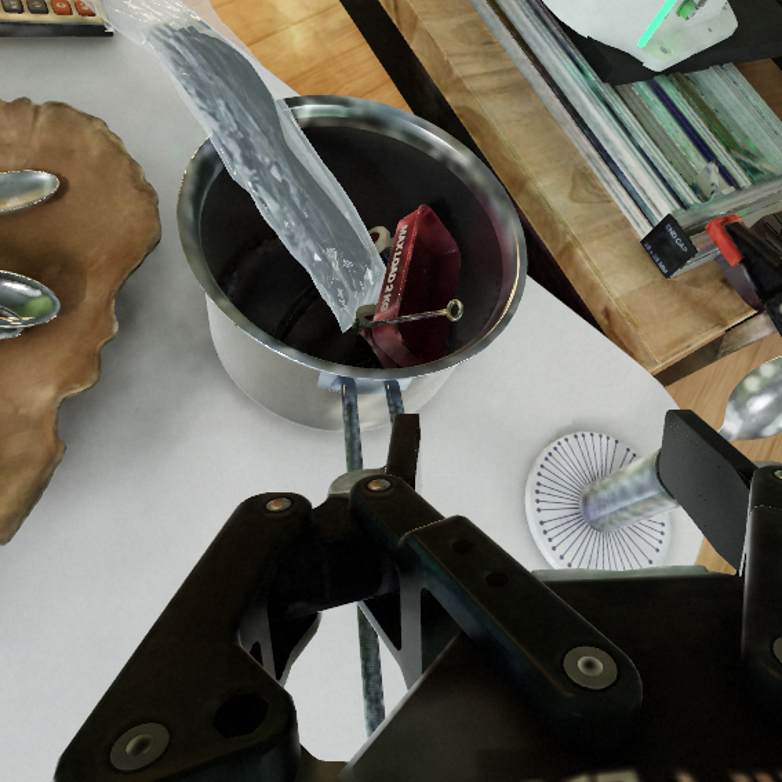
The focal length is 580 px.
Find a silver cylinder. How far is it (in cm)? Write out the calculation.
Pixel: (617, 508)
Endpoints: (616, 470), (635, 523)
Span in pixels = sqrt((635 - 616)**2 + (523 - 470)**2) = 56 px
Actual span ~ 3.2 cm
Depth = focal length * actual span / span in pixels = 580 * 3.2 / 56 = 33.1 cm
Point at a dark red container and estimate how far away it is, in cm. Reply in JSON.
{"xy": [426, 254], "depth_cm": 37.0}
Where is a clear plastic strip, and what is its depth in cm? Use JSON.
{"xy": [177, 8], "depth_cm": 27.7}
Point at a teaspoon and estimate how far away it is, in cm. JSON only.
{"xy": [766, 414], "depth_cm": 27.4}
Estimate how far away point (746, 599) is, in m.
0.080
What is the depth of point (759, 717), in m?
0.068
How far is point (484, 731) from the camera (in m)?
0.066
